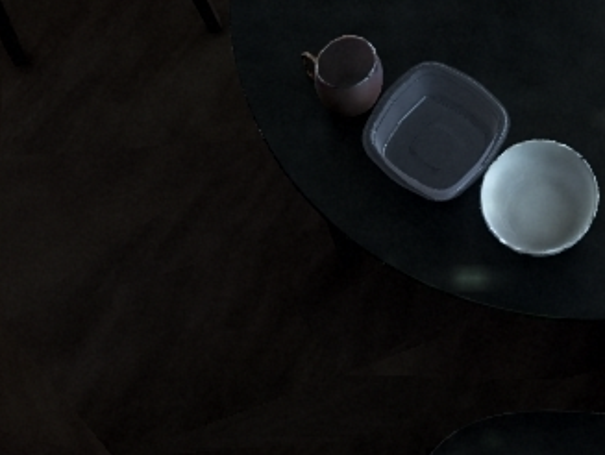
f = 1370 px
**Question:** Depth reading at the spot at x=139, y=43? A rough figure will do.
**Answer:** 2.9m

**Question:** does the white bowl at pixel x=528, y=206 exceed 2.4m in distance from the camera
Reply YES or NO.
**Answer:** NO

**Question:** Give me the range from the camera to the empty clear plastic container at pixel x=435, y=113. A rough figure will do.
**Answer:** 1.9m

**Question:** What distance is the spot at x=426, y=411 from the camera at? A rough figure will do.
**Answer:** 2.5m

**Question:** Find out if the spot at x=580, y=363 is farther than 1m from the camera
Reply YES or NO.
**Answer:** YES

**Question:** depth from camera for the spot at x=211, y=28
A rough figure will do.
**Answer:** 2.9m

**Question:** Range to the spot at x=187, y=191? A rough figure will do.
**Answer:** 2.8m

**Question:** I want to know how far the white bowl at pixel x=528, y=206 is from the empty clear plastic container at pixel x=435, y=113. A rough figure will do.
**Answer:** 0.2m

